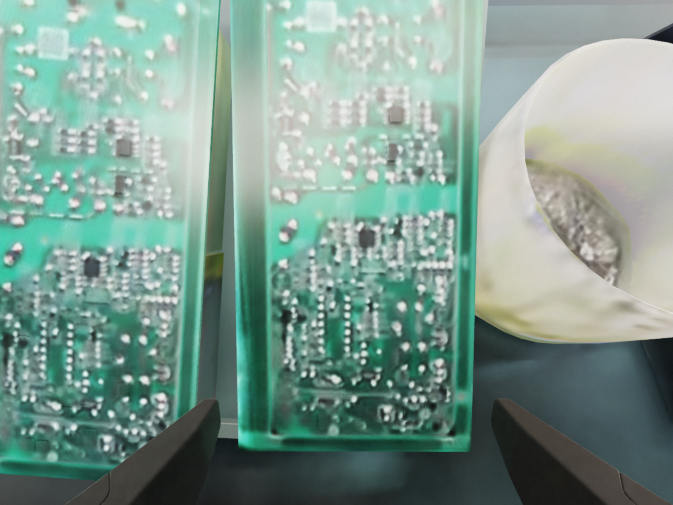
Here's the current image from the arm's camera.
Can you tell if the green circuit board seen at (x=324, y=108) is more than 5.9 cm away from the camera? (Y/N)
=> Y.
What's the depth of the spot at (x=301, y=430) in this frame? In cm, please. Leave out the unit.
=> 12.6
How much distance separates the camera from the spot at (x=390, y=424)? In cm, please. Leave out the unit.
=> 12.6
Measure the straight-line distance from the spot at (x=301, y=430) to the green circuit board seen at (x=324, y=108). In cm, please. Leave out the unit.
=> 11.2
